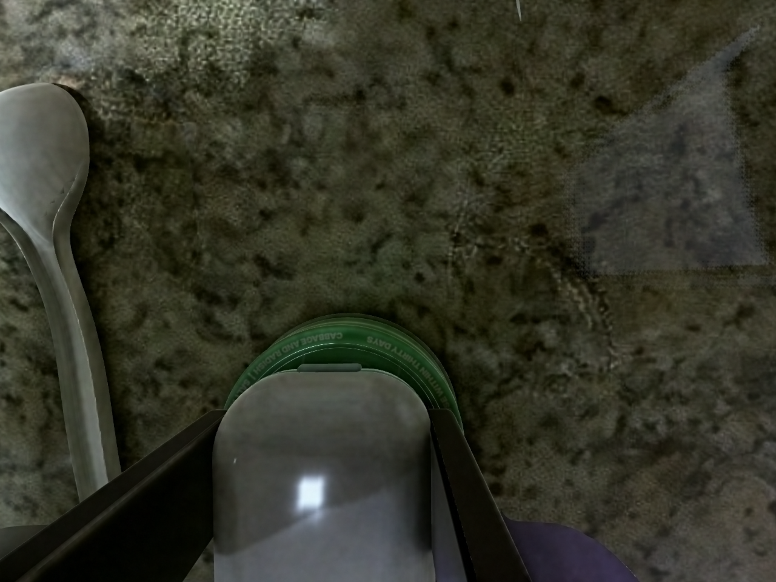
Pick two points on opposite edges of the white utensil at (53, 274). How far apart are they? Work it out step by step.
Real size: about 12.3 cm
Edges: (35, 83), (72, 469)
Apparent size = sqrt((72 - 35)^2 + (469 - 83)^2) = 388 px
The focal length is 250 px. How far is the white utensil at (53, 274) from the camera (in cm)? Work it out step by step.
Distance = focal length * real size / apparent size = 250 * 12.3 / 388 = 7.9 cm
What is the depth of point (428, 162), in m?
0.085
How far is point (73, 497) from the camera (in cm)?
8.7
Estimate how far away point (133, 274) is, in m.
0.086
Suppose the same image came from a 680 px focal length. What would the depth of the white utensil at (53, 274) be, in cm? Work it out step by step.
Distance = focal length * real size / apparent size = 680 * 12.3 / 388 = 21.6 cm
